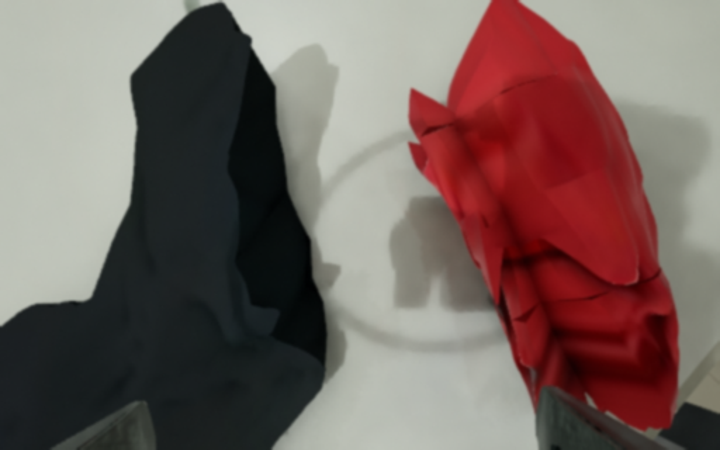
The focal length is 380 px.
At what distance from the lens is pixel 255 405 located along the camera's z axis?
0.24 m

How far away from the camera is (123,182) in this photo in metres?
0.28

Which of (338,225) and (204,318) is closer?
(204,318)

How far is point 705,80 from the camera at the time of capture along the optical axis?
1.017 ft

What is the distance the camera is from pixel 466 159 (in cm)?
22.8

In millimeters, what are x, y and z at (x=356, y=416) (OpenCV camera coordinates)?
(-2, 133, 262)

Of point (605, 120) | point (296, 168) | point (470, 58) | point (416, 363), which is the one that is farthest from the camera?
point (296, 168)

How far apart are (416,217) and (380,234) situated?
0.101 ft

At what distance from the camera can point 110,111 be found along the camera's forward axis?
0.961ft

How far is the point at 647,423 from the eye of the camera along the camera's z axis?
0.651 ft

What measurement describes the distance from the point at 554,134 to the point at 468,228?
0.221 ft

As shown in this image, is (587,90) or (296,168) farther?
(296,168)

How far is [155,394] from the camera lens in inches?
8.68

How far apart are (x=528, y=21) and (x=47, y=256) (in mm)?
362

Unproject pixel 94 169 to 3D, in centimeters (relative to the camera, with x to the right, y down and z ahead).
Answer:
(-20.1, -4.2, 28.5)

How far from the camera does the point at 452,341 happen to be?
27.1cm

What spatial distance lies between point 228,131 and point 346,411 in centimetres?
19.9
